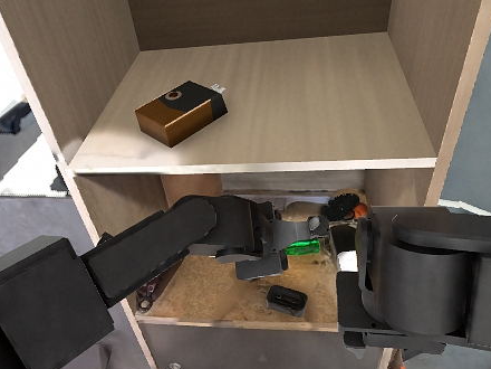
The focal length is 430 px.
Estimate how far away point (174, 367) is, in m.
0.743
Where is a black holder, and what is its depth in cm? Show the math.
Position in the image: (297, 313)
Opposite edges: (266, 294), (306, 306)
Size in the image = √((306 - 266)² + (306 - 294)²) = 42 px
True size ≈ 6.2 cm
Depth = focal length × true size / size in the image = 430 × 6.2 / 42 = 63.5 cm
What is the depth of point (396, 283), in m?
0.280
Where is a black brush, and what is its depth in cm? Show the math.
Position in the image: (340, 209)
Opposite edges: (341, 194), (346, 221)
Size in the image = √((346 - 341)² + (221 - 194)²) = 27 px
True size ≈ 5.0 cm
Depth = focal length × true size / size in the image = 430 × 5.0 / 27 = 79.6 cm
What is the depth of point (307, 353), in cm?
66.4
